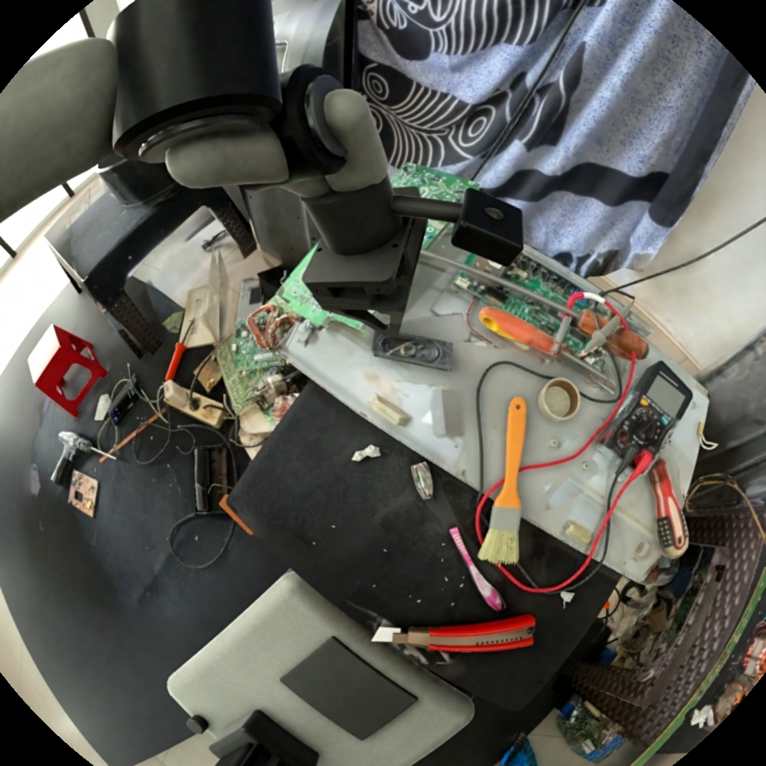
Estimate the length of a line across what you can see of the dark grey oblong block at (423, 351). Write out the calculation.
Physical size: about 8.8 cm
Endpoints: (372, 341), (453, 357)
Apparent size = sqrt((453 - 372)^2 + (357 - 341)^2) = 83 px
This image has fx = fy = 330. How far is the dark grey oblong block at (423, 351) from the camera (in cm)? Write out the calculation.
Distance = focal length * physical size / apparent size = 330 * 8.8 / 83 = 35.0 cm
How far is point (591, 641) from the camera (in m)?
0.546
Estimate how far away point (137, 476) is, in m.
0.737
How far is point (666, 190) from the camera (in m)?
0.231
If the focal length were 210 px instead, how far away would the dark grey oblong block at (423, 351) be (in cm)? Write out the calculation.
Distance = focal length * physical size / apparent size = 210 * 8.8 / 83 = 22.3 cm
